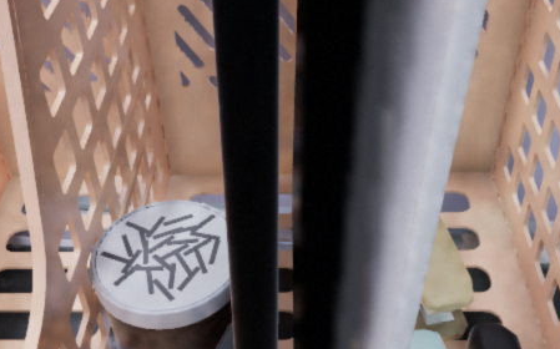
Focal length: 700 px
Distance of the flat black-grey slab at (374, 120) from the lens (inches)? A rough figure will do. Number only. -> 2
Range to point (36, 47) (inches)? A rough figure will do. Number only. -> 7
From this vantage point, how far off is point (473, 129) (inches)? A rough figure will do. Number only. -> 13
